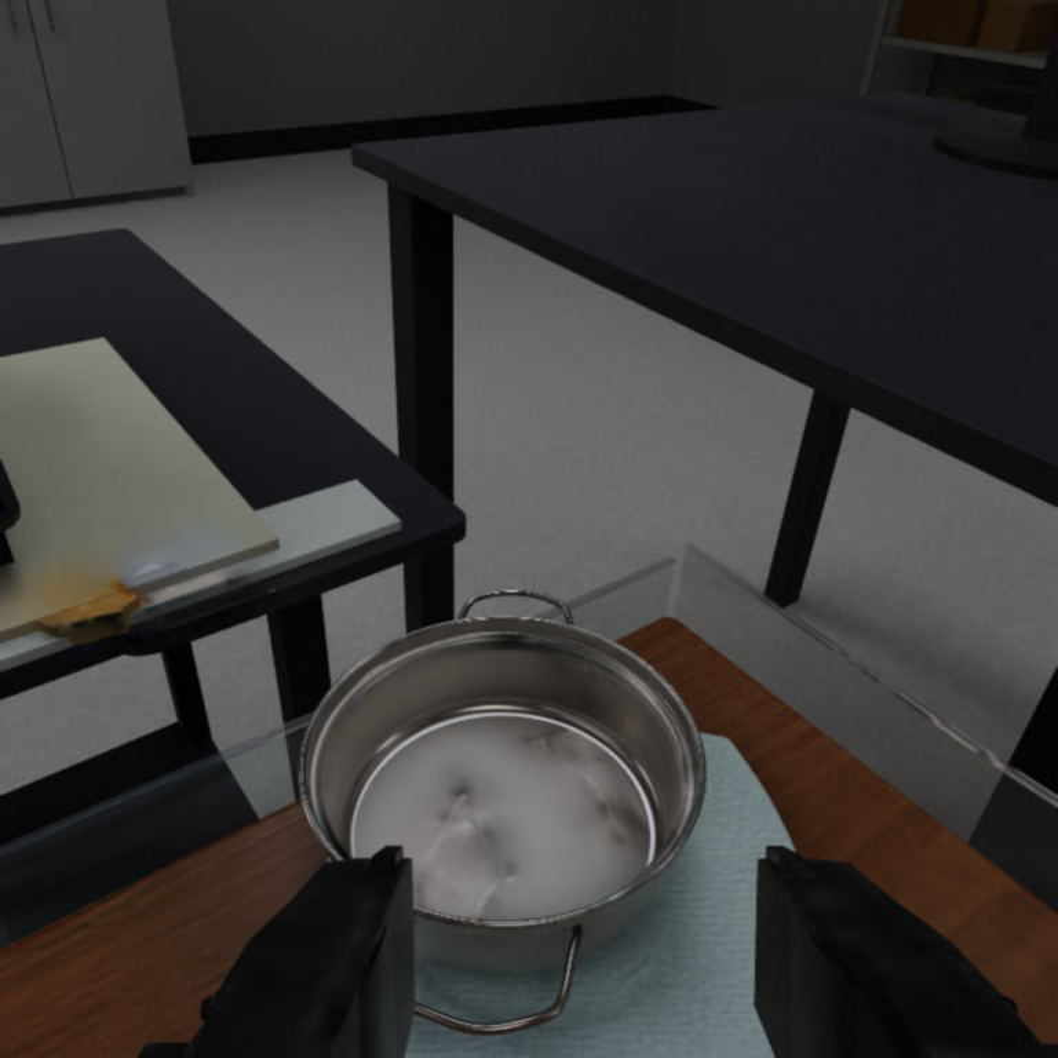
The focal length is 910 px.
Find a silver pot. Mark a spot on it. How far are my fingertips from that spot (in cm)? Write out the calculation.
Where the fingertips would meet: pixel (584, 932), depth ≈ 13.2 cm
Silver pot: pixel (459, 765), depth ≈ 25.9 cm
Forward = object depth - fingertip depth = 25.9 - 13.2 = 12.7 cm
Right of the fingertips ≈ -2.8 cm
Down from the fingertips ≈ 0.9 cm
Distance = √(forward² + right² + down²) = √(12.7² + (-2.8)² + 0.9²) = 13.0 cm
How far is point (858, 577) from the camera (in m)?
1.50
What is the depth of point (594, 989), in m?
0.21
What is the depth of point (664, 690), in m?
0.25
